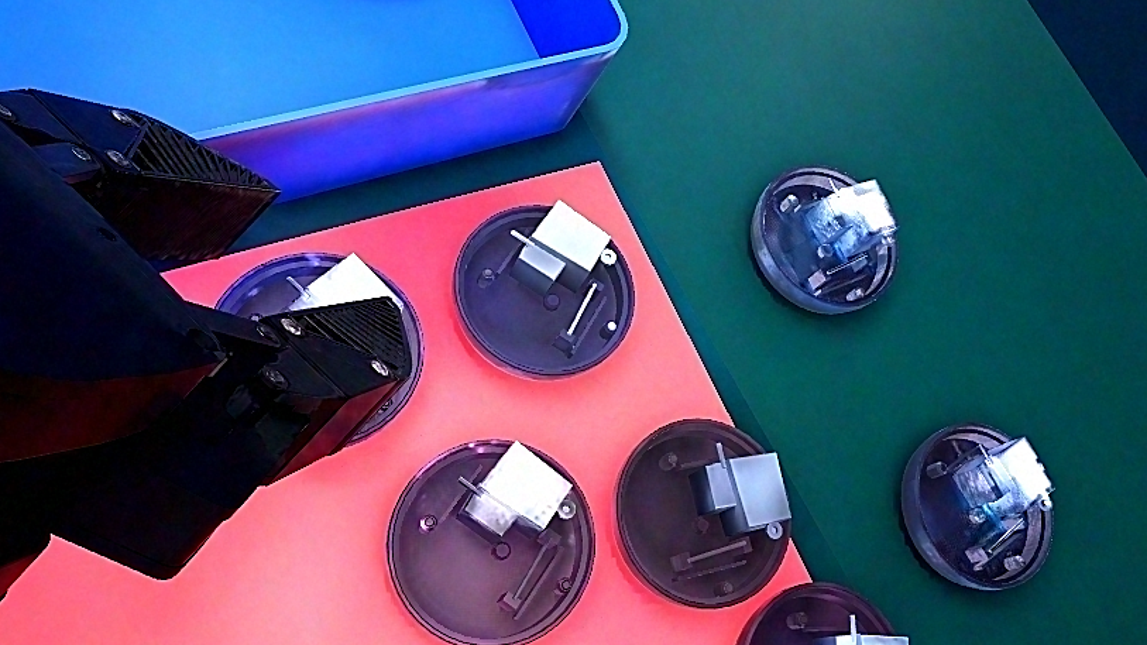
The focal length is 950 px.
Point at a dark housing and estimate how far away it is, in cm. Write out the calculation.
Position in the image: (515, 291)
Edges: (514, 207), (571, 378)
Size in the image = √((571 - 514)² + (378 - 207)²) = 180 px
Real size ≈ 6.5 cm
Distance = focal length · real size / size in the image = 950 · 6.5 / 180 = 34.3 cm
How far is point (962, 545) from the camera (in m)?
0.37
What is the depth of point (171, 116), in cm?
31.4
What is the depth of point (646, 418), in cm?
34.4
